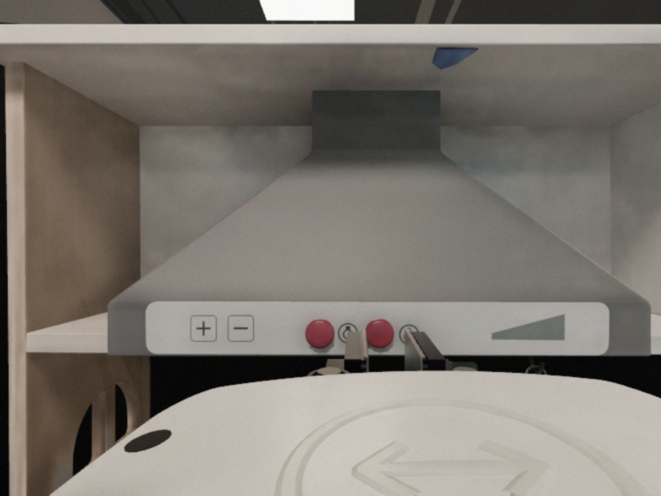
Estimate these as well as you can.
| true distance the spot at (561, 42) to the spot at (346, 232) (millimeters) | 125 |
| the spot at (561, 42) depth value (millimeters) | 158 |
| depth excess of the spot at (346, 232) over the spot at (410, 365) (millimeters) | 56 |
| estimated 3D distance, the spot at (126, 258) to the spot at (559, 122) (millimeters) | 308 |
| est. distance the spot at (633, 195) to the spot at (410, 365) (millimeters) | 211 |
